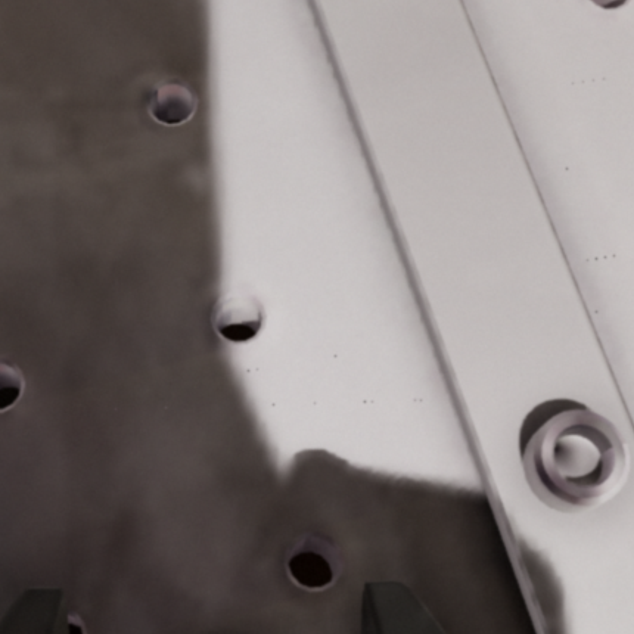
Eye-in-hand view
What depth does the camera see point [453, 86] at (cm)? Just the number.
15.7
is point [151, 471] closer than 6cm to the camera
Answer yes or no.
No.
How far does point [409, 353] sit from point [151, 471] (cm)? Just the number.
2.8
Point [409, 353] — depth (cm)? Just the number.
15.2
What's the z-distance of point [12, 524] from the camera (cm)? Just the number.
14.5
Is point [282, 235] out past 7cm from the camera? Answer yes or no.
Yes.
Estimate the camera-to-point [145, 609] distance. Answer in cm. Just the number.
14.3
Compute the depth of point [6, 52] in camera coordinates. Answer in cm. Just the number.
16.0
